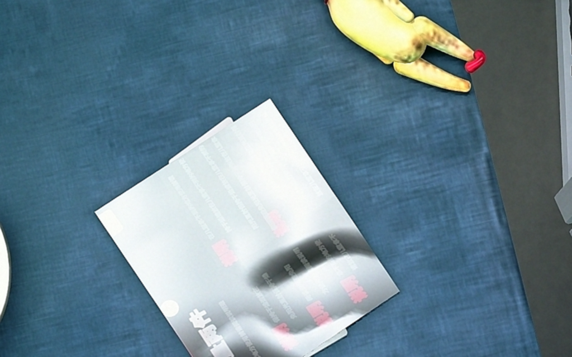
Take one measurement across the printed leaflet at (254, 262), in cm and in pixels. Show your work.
Real size ≈ 14.0 cm
Opposite edges: (180, 152), (316, 353)
Size in the image = √((316 − 180)² + (353 − 152)²) = 243 px
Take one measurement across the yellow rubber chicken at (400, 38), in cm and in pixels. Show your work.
Real size ≈ 3.3 cm
Opposite edges: (385, 64), (413, 17)
Size in the image = √((413 − 385)² + (64 − 17)²) = 55 px
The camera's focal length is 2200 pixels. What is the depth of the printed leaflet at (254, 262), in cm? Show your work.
Depth = focal length × real size / size in the image = 2200 × 14.0 / 243 = 126.7 cm
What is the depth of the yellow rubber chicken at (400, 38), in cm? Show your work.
Depth = focal length × real size / size in the image = 2200 × 3.3 / 55 = 132.0 cm
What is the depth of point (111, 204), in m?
1.260
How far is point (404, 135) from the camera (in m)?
1.273
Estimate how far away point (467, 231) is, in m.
1.262
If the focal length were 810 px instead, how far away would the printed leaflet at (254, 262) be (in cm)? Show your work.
Depth = focal length × real size / size in the image = 810 × 14.0 / 243 = 46.7 cm
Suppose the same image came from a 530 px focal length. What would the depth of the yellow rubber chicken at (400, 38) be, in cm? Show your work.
Depth = focal length × real size / size in the image = 530 × 3.3 / 55 = 31.8 cm
